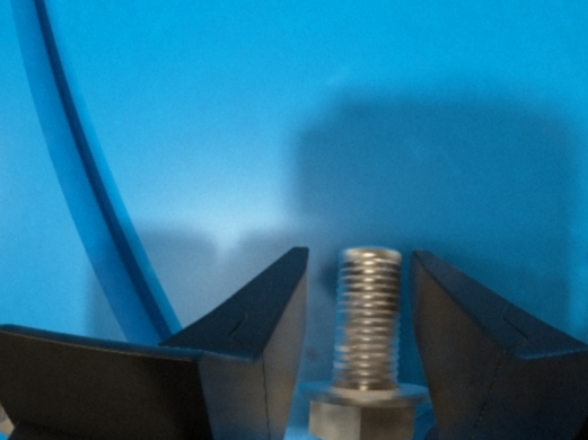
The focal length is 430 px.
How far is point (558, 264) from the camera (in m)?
0.116
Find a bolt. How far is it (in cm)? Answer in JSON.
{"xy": [373, 267], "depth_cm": 10.0}
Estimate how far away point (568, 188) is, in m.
0.117
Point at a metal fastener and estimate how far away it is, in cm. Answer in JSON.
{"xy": [409, 395], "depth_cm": 8.6}
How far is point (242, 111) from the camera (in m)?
0.118
